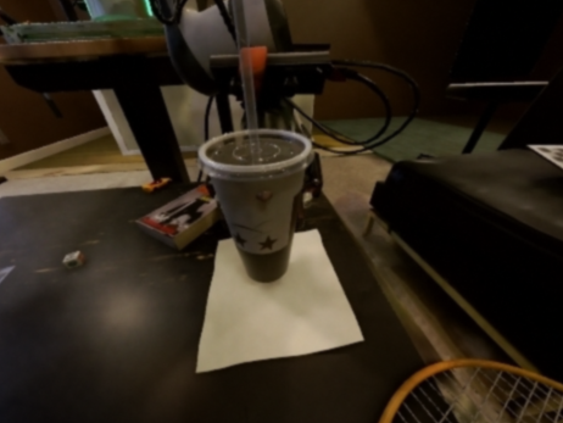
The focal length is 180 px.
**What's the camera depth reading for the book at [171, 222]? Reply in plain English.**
Measured from the camera, the book at [171, 222] is 11.9 inches away.

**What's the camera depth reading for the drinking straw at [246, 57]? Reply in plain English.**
Measured from the camera, the drinking straw at [246, 57] is 4.1 inches away.

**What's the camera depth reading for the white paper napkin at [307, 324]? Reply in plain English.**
Measured from the camera, the white paper napkin at [307, 324] is 8.0 inches away.

